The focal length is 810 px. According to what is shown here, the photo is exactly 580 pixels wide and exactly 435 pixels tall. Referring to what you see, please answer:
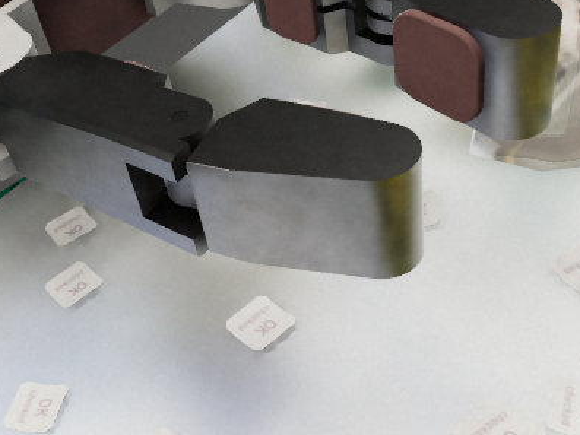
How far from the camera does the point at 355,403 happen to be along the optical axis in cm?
28.1

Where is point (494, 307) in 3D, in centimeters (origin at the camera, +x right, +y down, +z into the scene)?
(7.1, 3.2, 30.4)

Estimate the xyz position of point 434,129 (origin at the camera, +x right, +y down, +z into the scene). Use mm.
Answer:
(64, -40, 382)

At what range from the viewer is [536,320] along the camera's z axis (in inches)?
11.70

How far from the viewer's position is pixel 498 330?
296mm

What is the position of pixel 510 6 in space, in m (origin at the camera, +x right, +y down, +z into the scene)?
(0.056, -0.055, 0.223)

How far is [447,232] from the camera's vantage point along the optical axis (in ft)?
1.094

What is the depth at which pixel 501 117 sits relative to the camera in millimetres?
231

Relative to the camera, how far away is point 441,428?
27.1 centimetres

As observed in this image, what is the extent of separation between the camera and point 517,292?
0.307 meters

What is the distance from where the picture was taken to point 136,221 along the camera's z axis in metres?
0.227

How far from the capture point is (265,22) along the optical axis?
0.956 ft

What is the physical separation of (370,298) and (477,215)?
59mm

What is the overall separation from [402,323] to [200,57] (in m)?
0.226

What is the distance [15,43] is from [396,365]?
168 millimetres
